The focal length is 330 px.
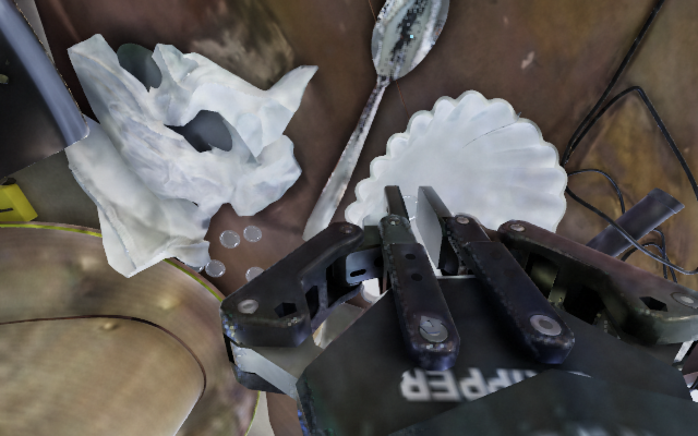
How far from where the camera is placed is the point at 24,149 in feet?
0.731

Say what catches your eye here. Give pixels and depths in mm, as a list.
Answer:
- white crumpled sheet (158, 219): 267 mm
- long dark pole (657, 201): 224 mm
- metal spoon (393, 32): 216 mm
- black cable (659, 123): 243 mm

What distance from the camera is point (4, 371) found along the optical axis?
9.21 inches

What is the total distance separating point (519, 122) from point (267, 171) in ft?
0.559

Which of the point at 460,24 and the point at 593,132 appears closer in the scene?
the point at 460,24

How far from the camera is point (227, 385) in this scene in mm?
369

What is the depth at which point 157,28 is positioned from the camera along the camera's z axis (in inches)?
8.59

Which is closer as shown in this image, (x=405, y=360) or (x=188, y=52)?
(x=405, y=360)

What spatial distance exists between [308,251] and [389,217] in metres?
0.037

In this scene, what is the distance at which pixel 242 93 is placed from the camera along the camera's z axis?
0.664 feet

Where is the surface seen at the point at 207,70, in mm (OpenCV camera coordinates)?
(-89, -93, 208)

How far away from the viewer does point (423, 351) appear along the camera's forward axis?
6.9 cm

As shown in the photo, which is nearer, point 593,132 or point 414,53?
point 414,53

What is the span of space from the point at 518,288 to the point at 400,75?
0.600 ft

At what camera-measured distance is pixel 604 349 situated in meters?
0.076

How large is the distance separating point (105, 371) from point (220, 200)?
164 millimetres

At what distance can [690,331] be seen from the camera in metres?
0.082

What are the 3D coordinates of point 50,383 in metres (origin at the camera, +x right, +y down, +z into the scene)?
(-0.215, 0.119, 0.238)
